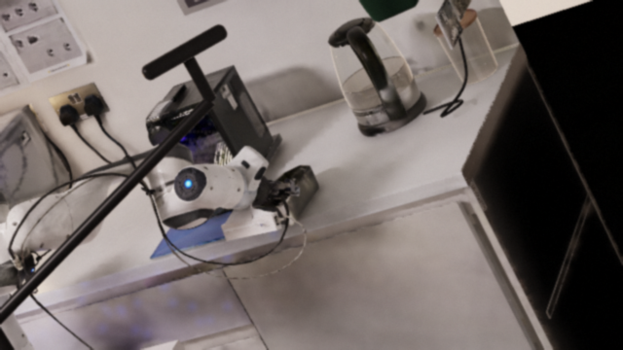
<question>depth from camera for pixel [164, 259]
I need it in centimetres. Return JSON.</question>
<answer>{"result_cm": 440}</answer>
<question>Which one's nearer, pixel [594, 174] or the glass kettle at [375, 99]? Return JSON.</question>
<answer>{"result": "glass kettle at [375, 99]"}</answer>
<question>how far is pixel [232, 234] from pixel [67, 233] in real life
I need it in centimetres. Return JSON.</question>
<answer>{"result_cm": 38}</answer>
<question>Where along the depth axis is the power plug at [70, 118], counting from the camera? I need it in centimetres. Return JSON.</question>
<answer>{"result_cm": 497}</answer>
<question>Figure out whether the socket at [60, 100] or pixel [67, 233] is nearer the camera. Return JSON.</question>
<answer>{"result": "pixel [67, 233]"}</answer>
